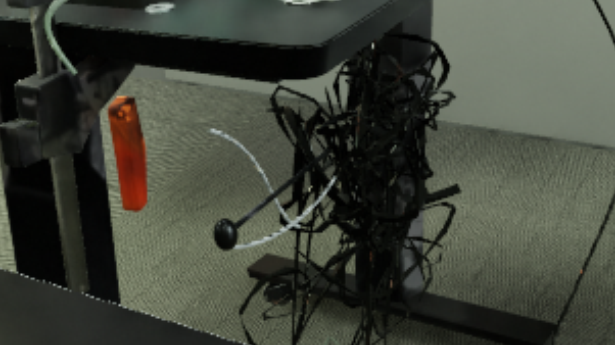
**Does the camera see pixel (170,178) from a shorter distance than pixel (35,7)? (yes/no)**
No.

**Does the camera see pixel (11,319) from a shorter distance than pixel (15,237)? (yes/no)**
Yes.

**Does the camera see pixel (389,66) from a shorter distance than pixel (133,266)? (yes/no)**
Yes.

